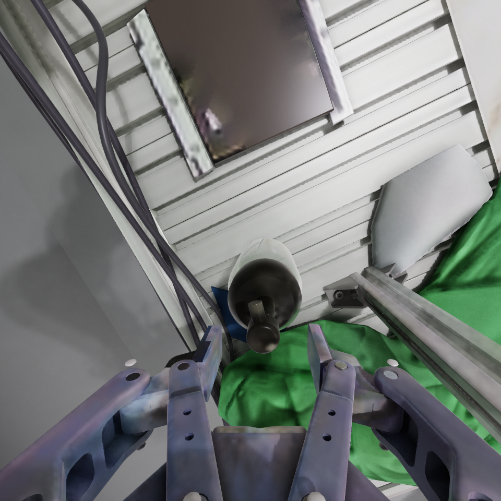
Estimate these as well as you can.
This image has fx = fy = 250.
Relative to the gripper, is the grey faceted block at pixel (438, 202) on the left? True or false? False.
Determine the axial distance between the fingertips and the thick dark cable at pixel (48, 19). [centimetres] Measured along the approach axis, the fingertips are short of the thick dark cable at pixel (48, 19) by 6.8 centimetres.
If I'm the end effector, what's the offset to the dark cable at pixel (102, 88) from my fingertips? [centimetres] Seen from the gripper's frame, the fingertips reach the dark cable at pixel (102, 88) by moving 10.9 centimetres left, 15.6 centimetres up and 4.1 centimetres forward.
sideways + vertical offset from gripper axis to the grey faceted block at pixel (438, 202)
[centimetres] The alignment correction needed for the grey faceted block at pixel (438, 202) in the end effector's frame is 18.3 centimetres right and 8.2 centimetres up.
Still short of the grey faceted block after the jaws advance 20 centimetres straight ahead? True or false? False.
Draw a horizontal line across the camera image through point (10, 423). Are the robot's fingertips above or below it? The robot's fingertips appear above point (10, 423) in the camera image.
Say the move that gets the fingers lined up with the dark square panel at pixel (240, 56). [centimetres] Centering the claw on the dark square panel at pixel (240, 56) means moving it 2.6 centimetres left and 22.4 centimetres up.
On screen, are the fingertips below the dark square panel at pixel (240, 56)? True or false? True.
